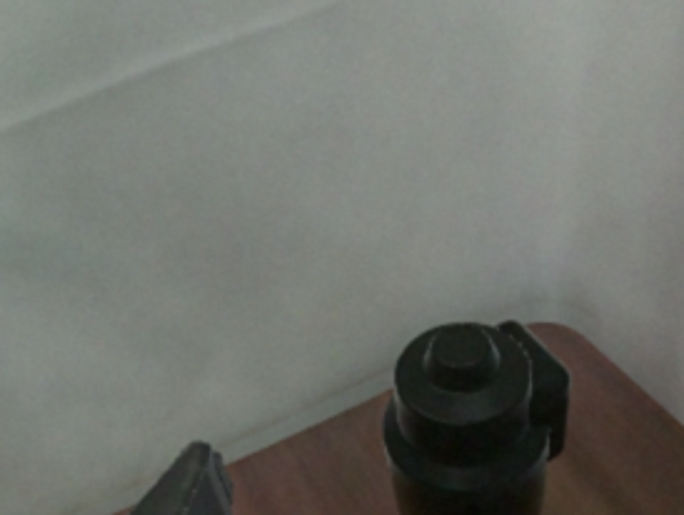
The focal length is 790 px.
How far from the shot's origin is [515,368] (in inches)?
3.11

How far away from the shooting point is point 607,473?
28.5cm

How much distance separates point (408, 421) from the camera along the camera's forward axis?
0.080 m

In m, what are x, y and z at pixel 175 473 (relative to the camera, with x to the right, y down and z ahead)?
(-0.022, 0.027, 0.096)

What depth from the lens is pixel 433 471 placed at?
8.1cm

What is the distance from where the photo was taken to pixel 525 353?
81 millimetres

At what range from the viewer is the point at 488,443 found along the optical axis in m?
0.077

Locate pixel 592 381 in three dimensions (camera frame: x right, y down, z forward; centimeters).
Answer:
(10.6, 5.4, 32.1)

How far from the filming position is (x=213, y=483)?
10.0 centimetres

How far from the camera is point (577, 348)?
1.102 ft
